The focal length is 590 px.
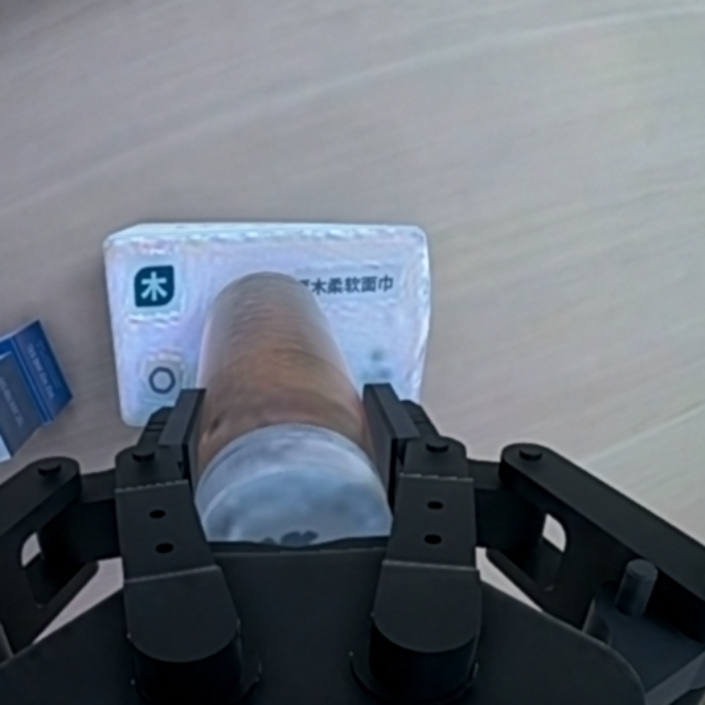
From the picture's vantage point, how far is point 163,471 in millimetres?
104

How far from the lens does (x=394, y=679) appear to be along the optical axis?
0.186 ft

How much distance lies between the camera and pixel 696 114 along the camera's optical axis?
340mm

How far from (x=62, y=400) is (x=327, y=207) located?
19.1 centimetres

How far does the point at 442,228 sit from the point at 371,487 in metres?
0.26

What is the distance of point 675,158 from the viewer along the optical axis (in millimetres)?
346

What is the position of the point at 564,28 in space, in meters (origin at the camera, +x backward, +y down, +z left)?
(-0.314, -0.198, -0.137)

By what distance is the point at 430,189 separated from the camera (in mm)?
331

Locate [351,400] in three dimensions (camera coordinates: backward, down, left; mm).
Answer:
(-142, 11, 0)

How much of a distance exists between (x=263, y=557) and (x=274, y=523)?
22 mm

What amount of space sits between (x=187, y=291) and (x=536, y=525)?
0.19 m

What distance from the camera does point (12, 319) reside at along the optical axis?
316mm

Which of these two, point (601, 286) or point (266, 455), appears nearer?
point (266, 455)

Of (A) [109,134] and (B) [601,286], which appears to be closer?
(A) [109,134]

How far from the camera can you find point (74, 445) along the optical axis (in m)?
0.34

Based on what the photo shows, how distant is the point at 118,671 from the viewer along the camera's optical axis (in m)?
0.06

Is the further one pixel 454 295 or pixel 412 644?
pixel 454 295

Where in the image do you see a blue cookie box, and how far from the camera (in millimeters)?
(23, 339), 291 millimeters
